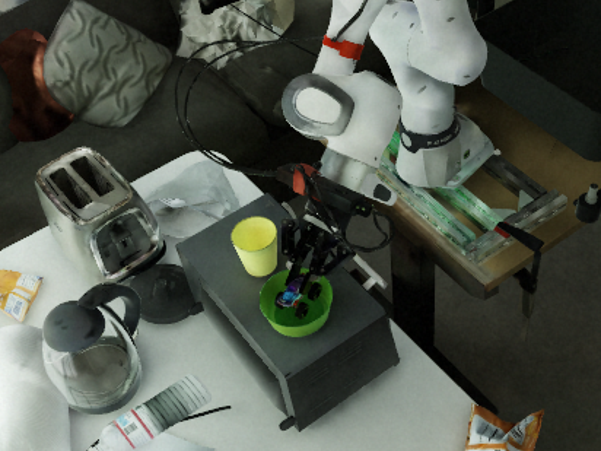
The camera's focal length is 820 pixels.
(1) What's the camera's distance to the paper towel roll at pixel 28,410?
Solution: 139 centimeters
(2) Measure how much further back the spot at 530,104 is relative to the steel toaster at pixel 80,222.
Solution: 34 centimeters
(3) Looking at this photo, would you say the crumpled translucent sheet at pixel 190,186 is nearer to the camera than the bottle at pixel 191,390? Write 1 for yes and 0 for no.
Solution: 0
